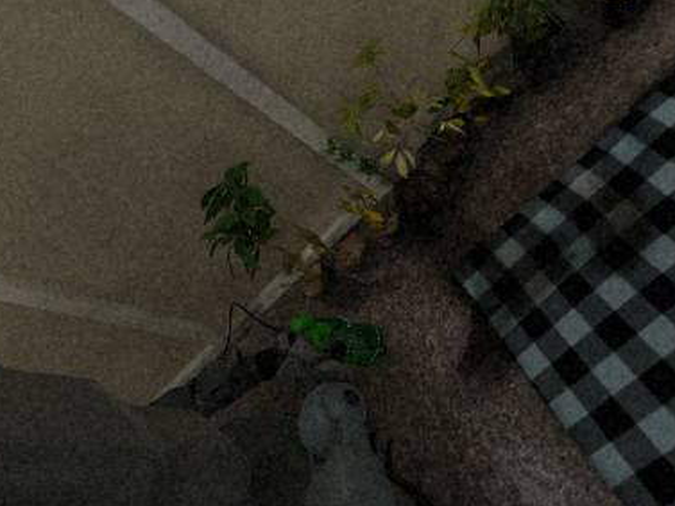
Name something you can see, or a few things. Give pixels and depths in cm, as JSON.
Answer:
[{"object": "plant bag", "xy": [369, 258], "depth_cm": 109.6}]

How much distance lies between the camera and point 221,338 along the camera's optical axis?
4.757 ft

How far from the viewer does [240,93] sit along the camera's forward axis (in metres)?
0.87

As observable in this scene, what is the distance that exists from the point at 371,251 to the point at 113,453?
0.73 metres

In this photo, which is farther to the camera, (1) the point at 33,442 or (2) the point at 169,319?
(2) the point at 169,319

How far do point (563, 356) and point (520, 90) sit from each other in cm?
65.0

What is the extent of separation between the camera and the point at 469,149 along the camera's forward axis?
973mm

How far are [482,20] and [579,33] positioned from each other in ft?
1.01

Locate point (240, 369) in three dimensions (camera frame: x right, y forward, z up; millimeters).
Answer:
(-202, 929, -237)

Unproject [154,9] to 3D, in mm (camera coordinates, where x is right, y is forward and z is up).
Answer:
(-320, 707, 436)

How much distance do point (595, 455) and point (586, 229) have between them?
0.39 metres

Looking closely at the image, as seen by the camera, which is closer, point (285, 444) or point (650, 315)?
point (650, 315)

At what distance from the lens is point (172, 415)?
0.69 metres

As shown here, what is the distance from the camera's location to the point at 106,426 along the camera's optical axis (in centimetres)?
52.8

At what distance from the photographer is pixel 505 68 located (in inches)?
41.62

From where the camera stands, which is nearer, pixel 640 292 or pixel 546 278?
pixel 640 292

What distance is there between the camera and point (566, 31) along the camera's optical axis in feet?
2.95

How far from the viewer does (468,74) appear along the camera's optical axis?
91.4cm
